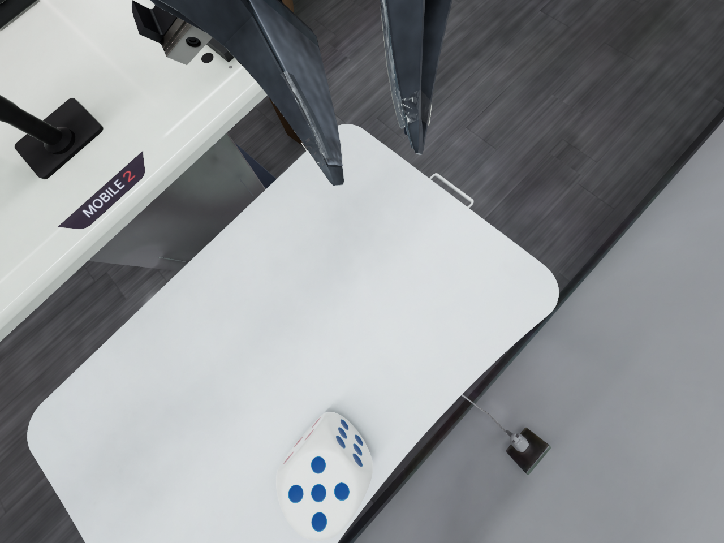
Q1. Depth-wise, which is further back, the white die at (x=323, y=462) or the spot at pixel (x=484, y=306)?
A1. the spot at pixel (x=484, y=306)

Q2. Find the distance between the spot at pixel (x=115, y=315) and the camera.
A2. 105.9 cm

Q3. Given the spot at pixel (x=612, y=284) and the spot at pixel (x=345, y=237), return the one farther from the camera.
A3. the spot at pixel (x=612, y=284)

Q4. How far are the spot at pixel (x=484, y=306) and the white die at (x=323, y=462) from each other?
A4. 28.1 cm

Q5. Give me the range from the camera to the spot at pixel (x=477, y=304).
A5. 32.8 cm

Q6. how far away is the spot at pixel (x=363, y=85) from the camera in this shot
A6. 121.7 cm

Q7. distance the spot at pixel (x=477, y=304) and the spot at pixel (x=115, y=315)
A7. 153.8 cm

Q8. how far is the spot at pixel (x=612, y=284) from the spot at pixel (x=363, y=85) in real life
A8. 143.5 cm

